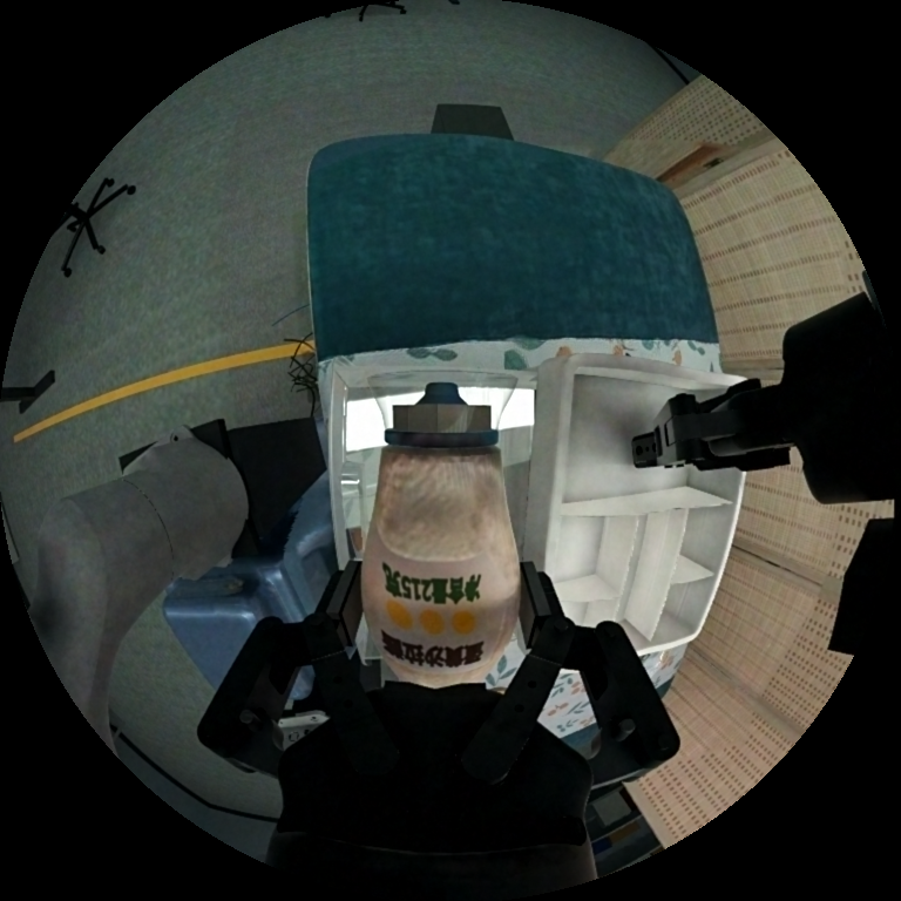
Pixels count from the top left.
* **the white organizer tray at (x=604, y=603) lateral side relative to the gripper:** right
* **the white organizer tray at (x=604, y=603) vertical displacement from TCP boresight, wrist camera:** down by 5.9 cm
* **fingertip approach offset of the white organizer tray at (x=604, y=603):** 2.6 cm
